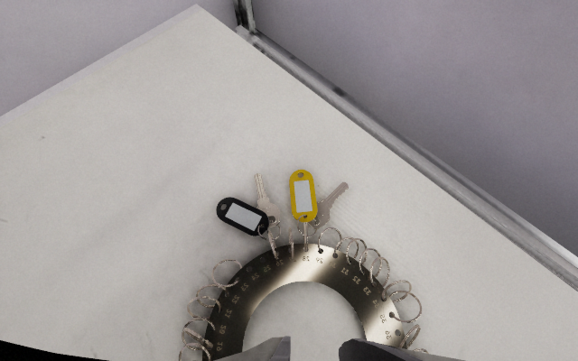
How far apart sideways are the gripper tips and the black tag seen at (242, 221), and in what direction?
(1) 4.8 cm left (2) 4.8 cm right
1

How far ahead of the fingertips, along the approach axis, is the key seen at (322, 207)?
(1) 12.0 cm (2) 5.8 cm
1

I need the distance between the fingertips and the yellow tag seen at (301, 197).
(1) 8.4 cm (2) 12.5 cm
2

Given the gripper's current pointing direction, how far ahead of the fingertips is the oval ring plate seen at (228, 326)?
(1) 3.7 cm (2) 6.9 cm (3) 1.9 cm
2

does the gripper need to shift right to line up with the oval ring plate
(1) No (2) Yes
1

